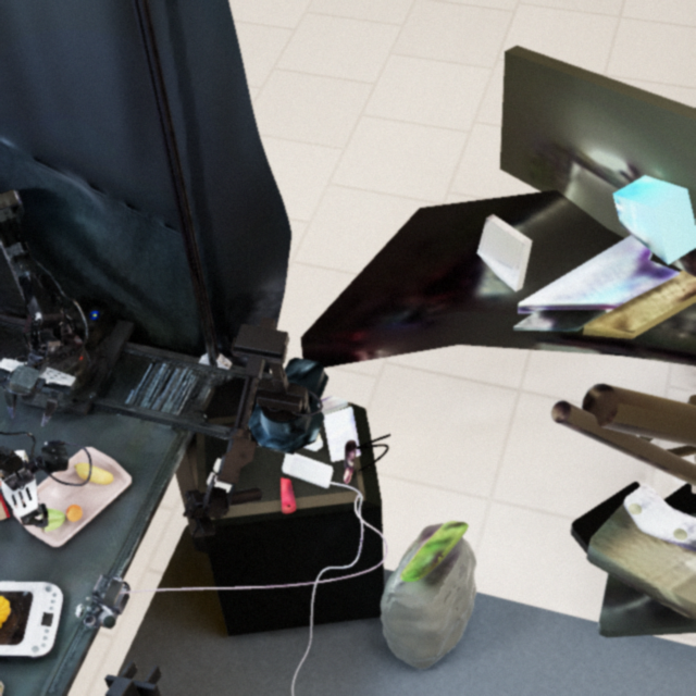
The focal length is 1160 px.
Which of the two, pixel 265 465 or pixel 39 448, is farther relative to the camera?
pixel 265 465

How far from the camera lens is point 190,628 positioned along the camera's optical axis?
3.041 metres

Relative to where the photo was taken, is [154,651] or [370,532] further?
[154,651]

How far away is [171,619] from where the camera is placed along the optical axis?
10.039 ft

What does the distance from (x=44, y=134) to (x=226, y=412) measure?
0.859 m

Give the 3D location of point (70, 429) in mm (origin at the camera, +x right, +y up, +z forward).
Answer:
(-606, -177, 2532)

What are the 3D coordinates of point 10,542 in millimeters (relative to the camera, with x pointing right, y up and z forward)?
(-683, -393, 2349)

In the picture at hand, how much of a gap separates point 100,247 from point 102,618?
2.640 feet

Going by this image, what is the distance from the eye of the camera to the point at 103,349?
2.640 meters

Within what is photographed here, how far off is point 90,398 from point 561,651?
135.6 cm

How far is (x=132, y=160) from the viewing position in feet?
7.283

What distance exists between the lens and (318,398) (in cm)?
240.3

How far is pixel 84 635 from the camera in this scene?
7.245 ft

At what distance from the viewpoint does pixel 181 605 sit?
3.086 m

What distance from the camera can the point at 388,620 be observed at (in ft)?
9.196

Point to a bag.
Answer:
[418, 626]

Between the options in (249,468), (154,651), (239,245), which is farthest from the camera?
(154,651)

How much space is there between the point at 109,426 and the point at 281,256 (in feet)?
1.748
